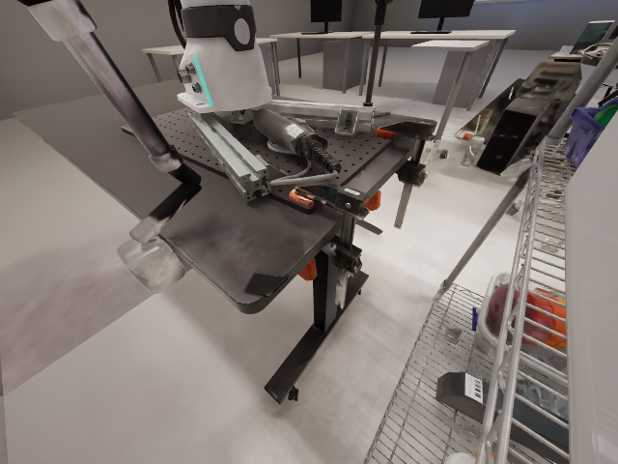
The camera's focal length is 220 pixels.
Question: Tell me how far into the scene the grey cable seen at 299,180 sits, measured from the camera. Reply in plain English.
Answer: The range from the camera to the grey cable seen at 299,180 is 24.1 centimeters.

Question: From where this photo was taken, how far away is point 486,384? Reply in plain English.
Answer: Measured from the camera, point 486,384 is 56.8 centimeters away.

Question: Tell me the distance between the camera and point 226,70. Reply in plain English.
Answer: The z-distance from the camera to point 226,70 is 38.4 centimeters.

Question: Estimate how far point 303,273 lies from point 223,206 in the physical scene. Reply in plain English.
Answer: The actual distance between point 223,206 and point 303,273 is close to 19.2 centimeters.

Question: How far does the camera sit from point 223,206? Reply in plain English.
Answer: Point 223,206 lies at roughly 31.7 centimeters from the camera.

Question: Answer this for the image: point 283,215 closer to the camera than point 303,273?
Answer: yep

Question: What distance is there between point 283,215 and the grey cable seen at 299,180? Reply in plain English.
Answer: The estimated distance from the grey cable seen at 299,180 to point 283,215 is 7.1 centimeters.

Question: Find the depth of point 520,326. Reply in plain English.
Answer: The distance from the camera to point 520,326 comes out to 21.4 centimeters.

